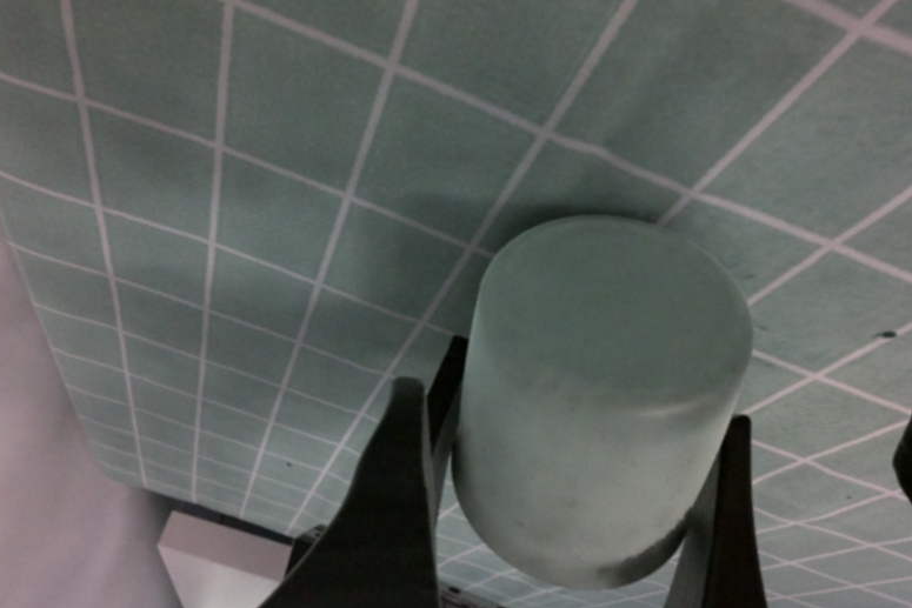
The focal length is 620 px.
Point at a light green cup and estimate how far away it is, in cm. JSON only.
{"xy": [605, 486], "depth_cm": 13.9}
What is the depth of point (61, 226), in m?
0.225
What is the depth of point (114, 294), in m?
0.260
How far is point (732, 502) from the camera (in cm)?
15.8
